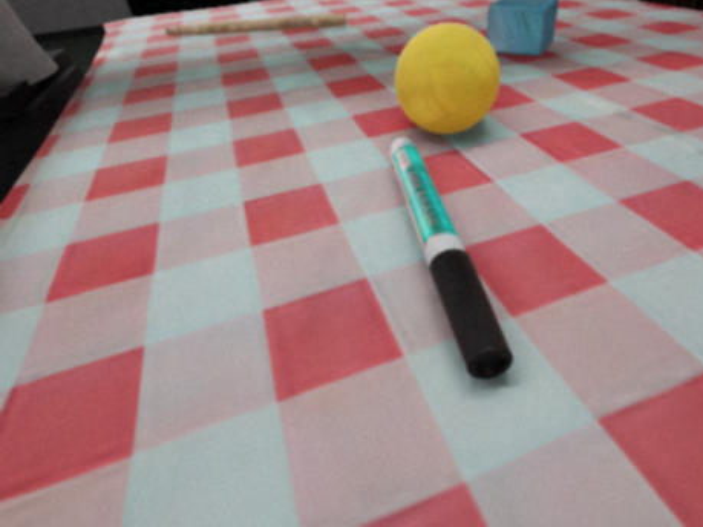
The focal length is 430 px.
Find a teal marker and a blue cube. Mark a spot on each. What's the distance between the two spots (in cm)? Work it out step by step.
Teal marker: pixel (429, 204), depth ≈ 18.0 cm
Blue cube: pixel (536, 17), depth ≈ 36.5 cm
Difference in the image plane ≈ 20.0 cm
Depth difference = 36.5 - 18.0 = 18.5 cm
Straight-line distance = √(difference in the image plane² + depth difference²) = √(20.0² + 18.5²) = 27.2 cm
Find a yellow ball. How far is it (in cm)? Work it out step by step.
Location: (449, 95)
Edges: (447, 23), (447, 133)
Apparent span = 133 - 23 = 110 px
Real span ≈ 5.9 cm
Depth = focal length · real span / apparent span = 430 · 5.9 / 110 = 23.1 cm
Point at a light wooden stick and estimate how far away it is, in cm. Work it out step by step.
Location: (253, 26)
Edges: (165, 31), (347, 18)
Apparent span = √((347 - 165)² + (31 - 18)²) = 182 px
Real span ≈ 23.8 cm
Depth = focal length · real span / apparent span = 430 · 23.8 / 182 = 56.2 cm
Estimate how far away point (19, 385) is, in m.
0.14
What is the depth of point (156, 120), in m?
0.33
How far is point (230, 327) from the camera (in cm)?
15.5
